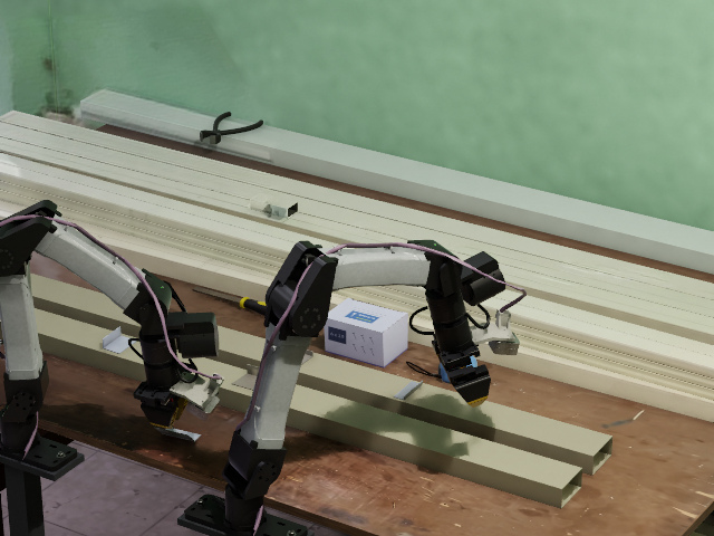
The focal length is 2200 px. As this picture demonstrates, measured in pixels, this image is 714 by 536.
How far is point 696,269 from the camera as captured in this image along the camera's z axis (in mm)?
4332

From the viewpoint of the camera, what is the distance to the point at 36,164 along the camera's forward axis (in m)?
4.559

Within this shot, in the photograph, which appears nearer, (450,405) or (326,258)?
(326,258)

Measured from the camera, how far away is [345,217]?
447.2 centimetres

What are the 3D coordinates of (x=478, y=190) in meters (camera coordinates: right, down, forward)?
(0.252, -0.162, 4.580)

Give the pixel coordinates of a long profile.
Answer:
(351, 163)

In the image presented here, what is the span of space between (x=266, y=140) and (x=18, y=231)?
139.0 centimetres

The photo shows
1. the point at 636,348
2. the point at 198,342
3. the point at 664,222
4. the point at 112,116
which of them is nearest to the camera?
the point at 198,342

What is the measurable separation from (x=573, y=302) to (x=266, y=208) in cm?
71.2

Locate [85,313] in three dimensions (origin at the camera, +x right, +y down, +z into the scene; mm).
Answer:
(-507, 84, 4102)

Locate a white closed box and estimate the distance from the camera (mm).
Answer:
(366, 322), 3977 mm

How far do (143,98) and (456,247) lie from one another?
1047 millimetres

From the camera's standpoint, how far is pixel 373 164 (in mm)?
4703

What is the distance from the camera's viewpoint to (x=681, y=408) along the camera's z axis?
3.817m

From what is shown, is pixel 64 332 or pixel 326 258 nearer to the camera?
pixel 326 258

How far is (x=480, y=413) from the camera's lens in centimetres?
375.0

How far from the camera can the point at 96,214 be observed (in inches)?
174.20

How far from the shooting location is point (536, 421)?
12.222 ft

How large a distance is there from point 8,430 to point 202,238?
2.470 feet
